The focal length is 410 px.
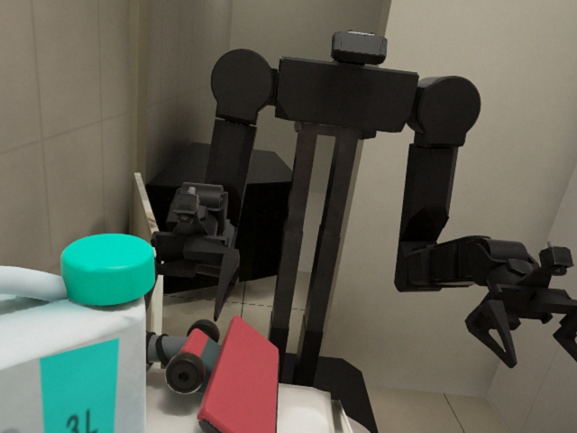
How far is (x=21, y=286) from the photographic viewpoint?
24.6 centimetres

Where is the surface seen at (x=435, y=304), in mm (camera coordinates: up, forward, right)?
(-356, 1691, 595)

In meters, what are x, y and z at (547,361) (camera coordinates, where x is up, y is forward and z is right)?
(-0.521, 1.523, 0.931)

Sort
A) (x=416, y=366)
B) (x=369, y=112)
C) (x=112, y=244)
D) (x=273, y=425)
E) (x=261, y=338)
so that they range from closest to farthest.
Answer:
1. (x=112, y=244)
2. (x=273, y=425)
3. (x=261, y=338)
4. (x=369, y=112)
5. (x=416, y=366)

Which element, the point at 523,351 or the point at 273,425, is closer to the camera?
the point at 273,425

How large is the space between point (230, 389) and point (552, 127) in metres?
1.509

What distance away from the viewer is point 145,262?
0.279 meters

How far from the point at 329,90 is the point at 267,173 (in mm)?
1306

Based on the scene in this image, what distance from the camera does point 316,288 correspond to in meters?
1.080

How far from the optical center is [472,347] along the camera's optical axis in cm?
176.9

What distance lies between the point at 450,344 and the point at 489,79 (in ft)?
3.465

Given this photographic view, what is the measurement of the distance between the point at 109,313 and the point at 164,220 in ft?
4.959

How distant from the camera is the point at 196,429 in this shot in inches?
15.55

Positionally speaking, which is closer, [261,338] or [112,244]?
[112,244]

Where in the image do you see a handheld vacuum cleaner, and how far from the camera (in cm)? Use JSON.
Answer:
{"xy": [215, 368], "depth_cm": 40.9}

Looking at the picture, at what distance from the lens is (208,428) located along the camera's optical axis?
0.338 m

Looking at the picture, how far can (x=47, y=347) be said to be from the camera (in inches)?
9.17

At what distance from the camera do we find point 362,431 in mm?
469
